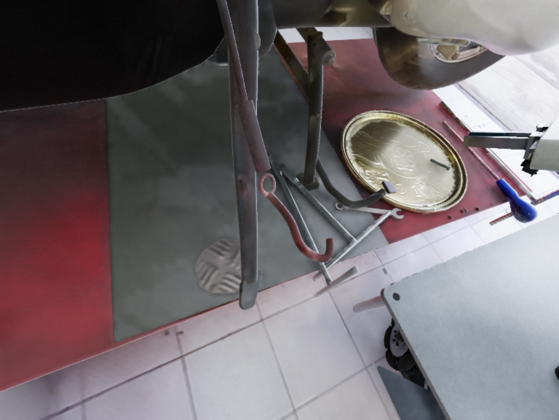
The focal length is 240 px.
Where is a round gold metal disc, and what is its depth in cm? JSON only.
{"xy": [392, 140], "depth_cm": 51.7}
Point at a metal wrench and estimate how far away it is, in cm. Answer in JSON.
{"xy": [367, 209], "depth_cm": 41.4}
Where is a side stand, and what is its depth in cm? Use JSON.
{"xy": [241, 41], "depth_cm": 13.9}
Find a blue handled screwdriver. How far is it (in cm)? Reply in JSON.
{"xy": [526, 214], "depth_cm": 44.4}
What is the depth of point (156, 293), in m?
0.310
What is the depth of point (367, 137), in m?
0.510
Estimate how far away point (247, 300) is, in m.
0.211
